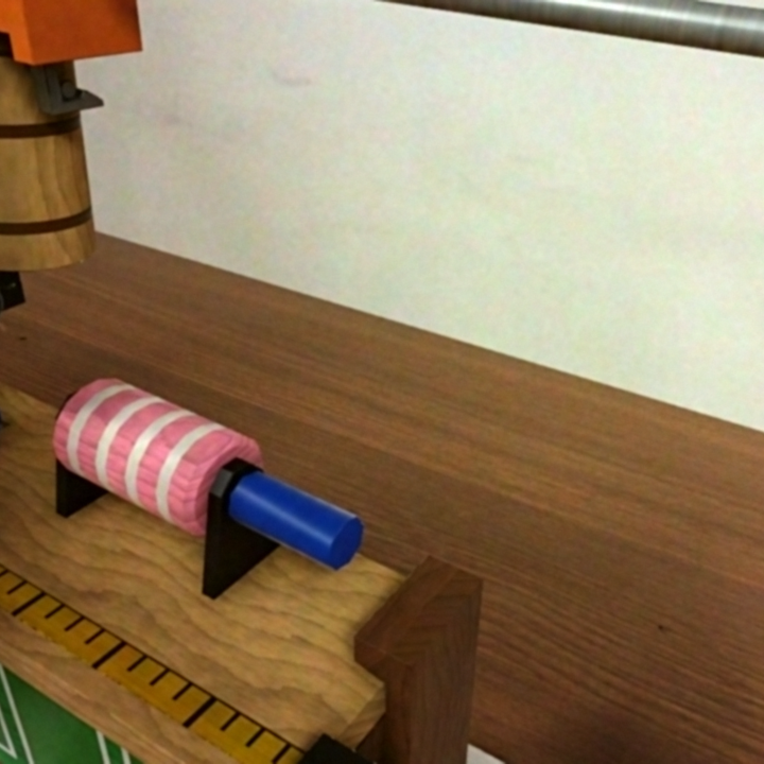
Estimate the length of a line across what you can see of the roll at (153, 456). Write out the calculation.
True size ≈ 2.9 cm
Endpoints: (130, 501), (179, 407)
Size in pixels = sqrt((179 - 130)^2 + (501 - 407)^2) = 106 px
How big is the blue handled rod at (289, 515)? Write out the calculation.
True size ≈ 3.7 cm
Endpoints: (234, 489), (357, 549)
Size in pixels = sqrt((357 - 234)^2 + (549 - 489)^2) = 137 px
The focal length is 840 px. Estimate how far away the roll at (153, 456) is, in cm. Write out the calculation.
Depth = focal length * true size / size in pixels = 840 * 2.9 / 106 = 23.0 cm
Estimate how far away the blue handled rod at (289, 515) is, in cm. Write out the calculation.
Depth = focal length * true size / size in pixels = 840 * 3.7 / 137 = 22.7 cm
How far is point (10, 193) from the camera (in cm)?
19.0
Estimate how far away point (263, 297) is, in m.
0.66
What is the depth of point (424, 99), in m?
0.55
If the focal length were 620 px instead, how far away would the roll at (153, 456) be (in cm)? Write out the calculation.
Depth = focal length * true size / size in pixels = 620 * 2.9 / 106 = 17.0 cm
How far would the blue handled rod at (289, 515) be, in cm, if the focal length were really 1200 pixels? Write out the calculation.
Depth = focal length * true size / size in pixels = 1200 * 3.7 / 137 = 32.4 cm
